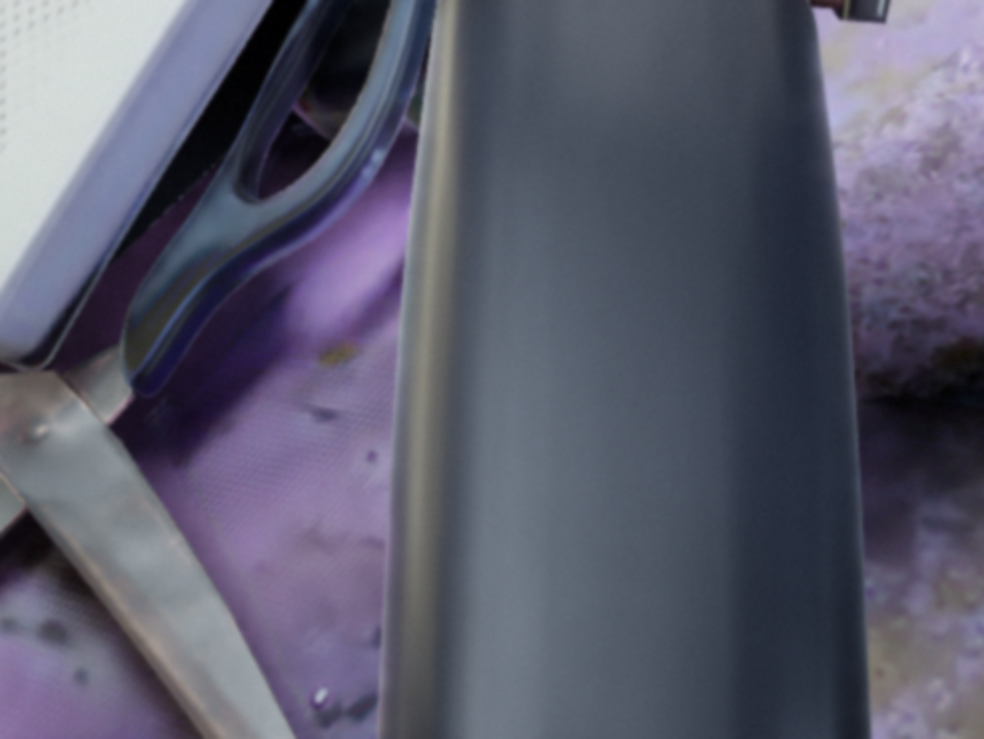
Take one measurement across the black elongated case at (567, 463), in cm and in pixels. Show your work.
True size ≈ 3.3 cm
Edges: (391, 458), (860, 473)
Size in the image = √((860 − 391)² + (473 − 458)²) = 469 px
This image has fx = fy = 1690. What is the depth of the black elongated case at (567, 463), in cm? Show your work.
Distance from the camera = focal length × true size / size in the image = 1690 × 3.3 / 469 = 11.9 cm
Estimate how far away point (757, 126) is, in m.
0.135
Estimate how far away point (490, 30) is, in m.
0.143
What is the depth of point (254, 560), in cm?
30.4
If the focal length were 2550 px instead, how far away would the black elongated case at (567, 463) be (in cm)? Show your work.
Distance from the camera = focal length × true size / size in the image = 2550 × 3.3 / 469 = 17.9 cm
